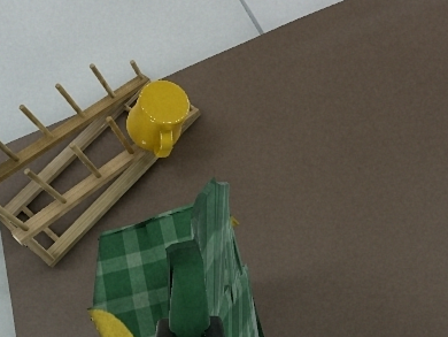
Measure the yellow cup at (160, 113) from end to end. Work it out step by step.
Real span ≈ 9.5 cm
Opposite edges: (141, 147), (176, 85)
Span in the image = √((176 − 141)² + (147 − 85)²) = 71 px
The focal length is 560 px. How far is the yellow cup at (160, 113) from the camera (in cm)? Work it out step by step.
Distance = focal length × real span ÷ span in the image = 560 × 9.5 ÷ 71 = 74.9 cm
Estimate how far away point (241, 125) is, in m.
0.797
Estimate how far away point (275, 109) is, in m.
0.798
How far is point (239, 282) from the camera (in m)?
0.407
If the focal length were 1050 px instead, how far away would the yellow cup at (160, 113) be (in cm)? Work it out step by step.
Distance = focal length × real span ÷ span in the image = 1050 × 9.5 ÷ 71 = 140.5 cm
